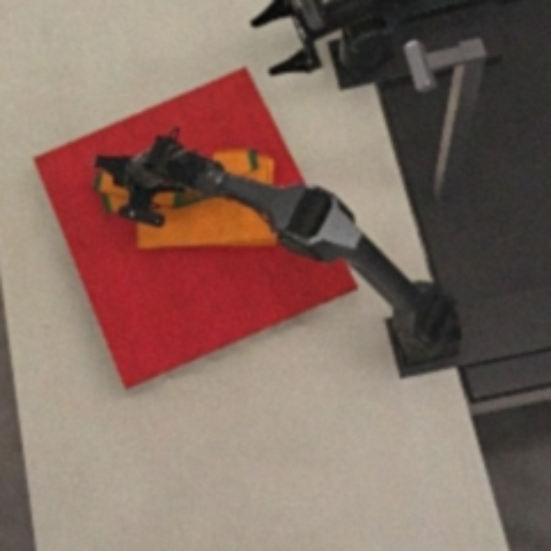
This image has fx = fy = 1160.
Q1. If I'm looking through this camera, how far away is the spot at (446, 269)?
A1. 6.9 feet

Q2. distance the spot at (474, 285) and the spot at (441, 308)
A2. 0.7 feet

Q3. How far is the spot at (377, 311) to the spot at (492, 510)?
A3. 1.3 feet

